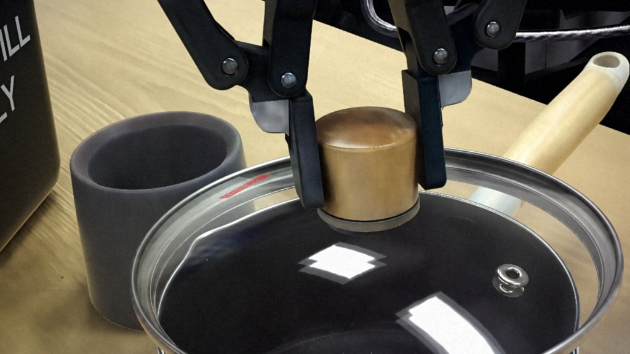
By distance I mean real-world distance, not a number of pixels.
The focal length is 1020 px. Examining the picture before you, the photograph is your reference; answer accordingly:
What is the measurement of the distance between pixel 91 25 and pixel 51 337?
0.447m

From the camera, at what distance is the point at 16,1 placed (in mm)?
560

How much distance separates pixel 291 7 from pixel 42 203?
0.375 meters

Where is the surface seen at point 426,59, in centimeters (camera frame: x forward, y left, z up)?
(32.0, -3.5, 3.7)

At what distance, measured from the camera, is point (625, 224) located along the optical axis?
1.856 ft

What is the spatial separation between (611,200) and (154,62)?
392 mm

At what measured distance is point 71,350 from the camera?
0.506 meters

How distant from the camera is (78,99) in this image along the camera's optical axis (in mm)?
767

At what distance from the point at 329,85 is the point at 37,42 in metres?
0.240

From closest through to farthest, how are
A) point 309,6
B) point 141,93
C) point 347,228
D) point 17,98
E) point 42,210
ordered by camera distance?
point 309,6
point 347,228
point 17,98
point 42,210
point 141,93

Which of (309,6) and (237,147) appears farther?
(237,147)

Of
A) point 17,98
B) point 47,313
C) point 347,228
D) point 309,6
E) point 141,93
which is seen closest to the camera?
point 309,6

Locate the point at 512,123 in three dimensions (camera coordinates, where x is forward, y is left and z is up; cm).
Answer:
(68.0, -13.2, 3.6)

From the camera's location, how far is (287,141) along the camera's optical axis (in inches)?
13.48

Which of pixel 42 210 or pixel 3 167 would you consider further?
pixel 42 210

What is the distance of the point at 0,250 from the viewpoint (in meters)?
0.575

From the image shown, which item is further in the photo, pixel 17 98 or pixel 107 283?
pixel 17 98

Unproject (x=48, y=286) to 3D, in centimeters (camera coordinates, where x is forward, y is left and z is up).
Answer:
(55.6, 14.6, -6.0)

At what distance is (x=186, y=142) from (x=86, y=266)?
0.277 feet

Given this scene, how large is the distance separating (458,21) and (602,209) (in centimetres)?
29.0

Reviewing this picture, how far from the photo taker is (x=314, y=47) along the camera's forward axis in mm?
820

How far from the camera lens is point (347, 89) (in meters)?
0.747

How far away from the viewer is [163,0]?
0.989 feet
